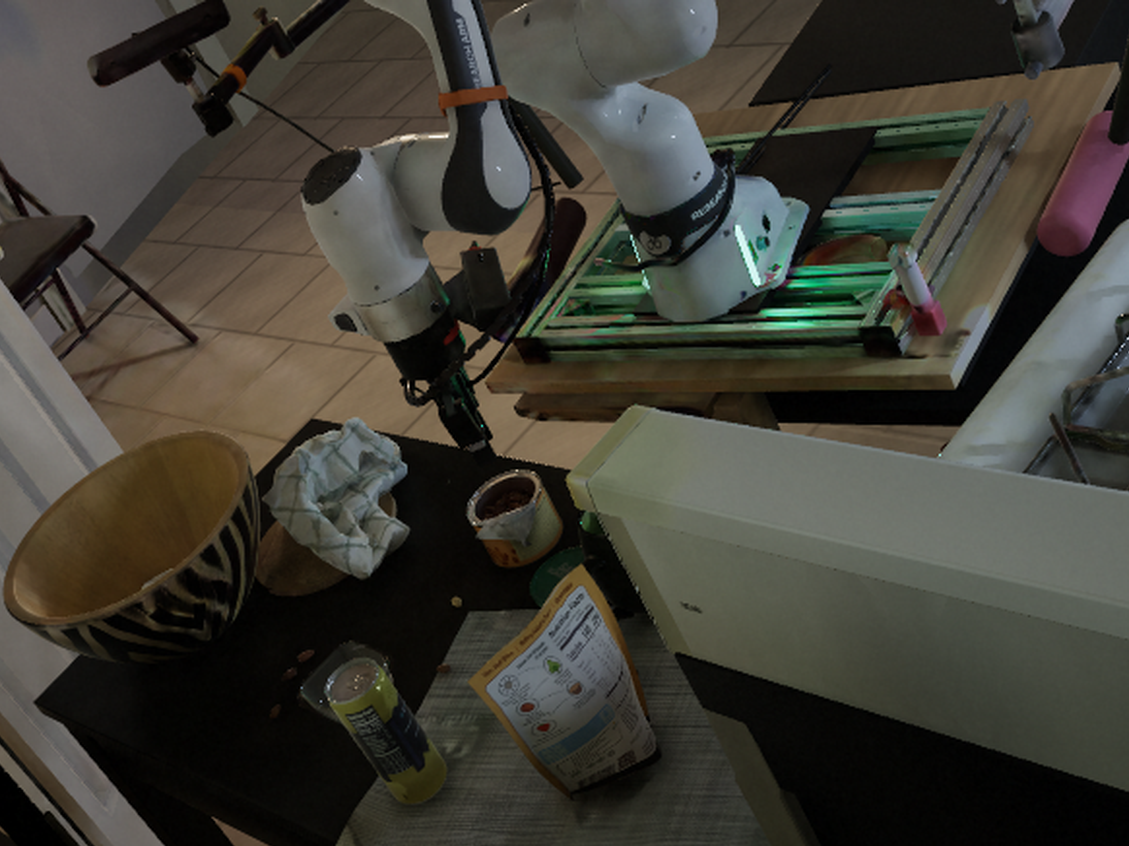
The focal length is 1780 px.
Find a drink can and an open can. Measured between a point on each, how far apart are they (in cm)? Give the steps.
Drink can: at (377, 730), depth ≈ 158.2 cm
Open can: at (501, 538), depth ≈ 182.4 cm
Offset in the image plane ≈ 19.8 cm
Depth offset = 182.4 - 158.2 = 24.2 cm
Total distance = sqrt(offset in the image plane^2 + depth offset^2) = sqrt(19.8^2 + 24.2^2) = 31.3 cm
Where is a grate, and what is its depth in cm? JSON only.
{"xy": [1071, 456], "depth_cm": 131.5}
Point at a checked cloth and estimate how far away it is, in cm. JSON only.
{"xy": [344, 507], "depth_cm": 198.0}
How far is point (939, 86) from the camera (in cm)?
225.2
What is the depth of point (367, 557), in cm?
192.8
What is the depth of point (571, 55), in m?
1.84
